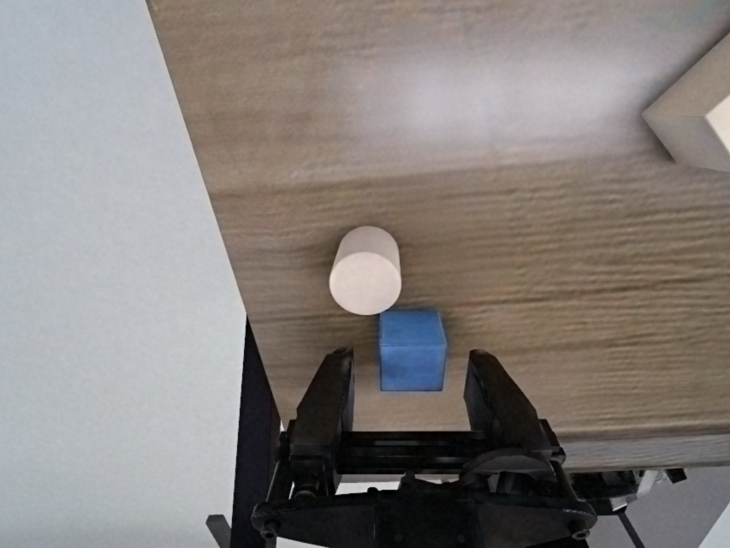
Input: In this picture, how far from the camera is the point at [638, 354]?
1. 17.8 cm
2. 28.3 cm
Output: 1
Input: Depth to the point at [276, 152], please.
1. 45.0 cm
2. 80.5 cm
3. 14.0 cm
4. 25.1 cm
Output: 3
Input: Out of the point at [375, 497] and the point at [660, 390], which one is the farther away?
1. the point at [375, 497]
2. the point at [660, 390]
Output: 2
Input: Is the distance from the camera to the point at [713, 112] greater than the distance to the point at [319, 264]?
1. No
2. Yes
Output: 1
